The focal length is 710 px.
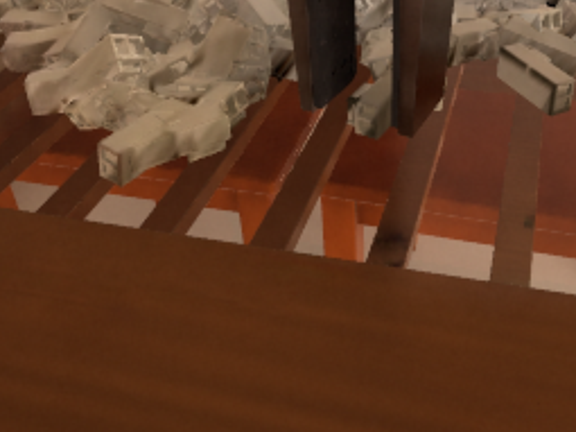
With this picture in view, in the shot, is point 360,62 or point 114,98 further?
point 360,62

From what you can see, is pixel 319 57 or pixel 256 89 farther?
pixel 256 89

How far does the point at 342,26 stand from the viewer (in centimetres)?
18.8

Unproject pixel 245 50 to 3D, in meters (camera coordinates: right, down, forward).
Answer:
(-0.012, -0.048, 0.207)

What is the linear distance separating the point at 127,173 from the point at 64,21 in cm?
8.8

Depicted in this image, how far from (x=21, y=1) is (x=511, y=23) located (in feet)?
0.582

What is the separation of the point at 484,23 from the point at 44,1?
0.157 metres

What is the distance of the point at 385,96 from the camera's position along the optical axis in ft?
0.652

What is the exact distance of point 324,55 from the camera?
184mm

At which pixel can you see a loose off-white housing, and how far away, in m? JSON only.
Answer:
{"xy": [531, 78], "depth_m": 0.207}

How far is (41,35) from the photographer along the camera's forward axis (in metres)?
0.241

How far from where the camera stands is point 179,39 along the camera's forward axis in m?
0.229

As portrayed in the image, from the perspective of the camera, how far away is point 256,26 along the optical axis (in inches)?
8.25

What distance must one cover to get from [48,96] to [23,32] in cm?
3.8

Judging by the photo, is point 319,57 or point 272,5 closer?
point 319,57

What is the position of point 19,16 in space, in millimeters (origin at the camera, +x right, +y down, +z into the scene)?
(-92, -69, 254)

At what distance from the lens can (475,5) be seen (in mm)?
244

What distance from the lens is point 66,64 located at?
0.742 ft
